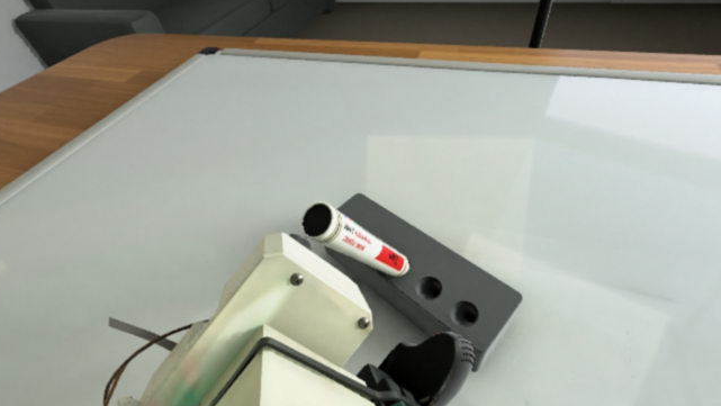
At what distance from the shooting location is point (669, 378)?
0.663ft

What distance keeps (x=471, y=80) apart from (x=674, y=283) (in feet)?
1.045

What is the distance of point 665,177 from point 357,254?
1.015 feet

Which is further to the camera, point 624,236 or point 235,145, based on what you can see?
point 235,145

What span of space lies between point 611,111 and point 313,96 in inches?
14.18

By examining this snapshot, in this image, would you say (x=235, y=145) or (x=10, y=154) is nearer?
(x=235, y=145)

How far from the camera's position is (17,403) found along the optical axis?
0.233 meters

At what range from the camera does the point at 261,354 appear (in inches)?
3.72

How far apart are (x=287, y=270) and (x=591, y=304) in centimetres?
22.9

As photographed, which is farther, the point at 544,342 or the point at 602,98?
the point at 602,98

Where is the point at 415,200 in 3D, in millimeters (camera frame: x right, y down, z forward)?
(51, -2, 320)

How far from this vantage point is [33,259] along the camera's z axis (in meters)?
0.321

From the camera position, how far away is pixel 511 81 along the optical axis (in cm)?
44.6

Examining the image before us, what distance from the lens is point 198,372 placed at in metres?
0.107

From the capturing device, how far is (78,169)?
1.358ft

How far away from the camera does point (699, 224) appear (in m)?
0.271

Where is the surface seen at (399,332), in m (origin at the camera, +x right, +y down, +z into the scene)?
(0.027, 0.089, 0.238)

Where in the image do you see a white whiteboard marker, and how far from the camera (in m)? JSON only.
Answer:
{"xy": [354, 237], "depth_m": 0.164}
